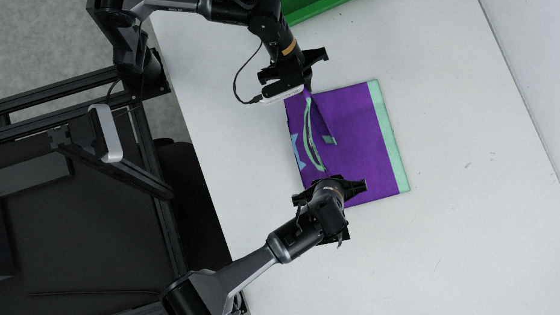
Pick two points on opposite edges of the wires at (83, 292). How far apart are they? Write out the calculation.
Actual size ≈ 29.9 cm
Endpoints: (34, 293), (157, 292)
Size in pixels = √((157 − 34)² + (293 − 292)²) = 123 px
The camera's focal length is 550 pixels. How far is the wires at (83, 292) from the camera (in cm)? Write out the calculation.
Depth = focal length × actual size ÷ size in pixels = 550 × 29.9 ÷ 123 = 133.7 cm
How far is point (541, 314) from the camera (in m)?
1.278
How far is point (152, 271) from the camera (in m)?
1.335
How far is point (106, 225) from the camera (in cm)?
135.4
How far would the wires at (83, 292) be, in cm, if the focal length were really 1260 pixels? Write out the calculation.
Depth = focal length × actual size ÷ size in pixels = 1260 × 29.9 ÷ 123 = 306.3 cm
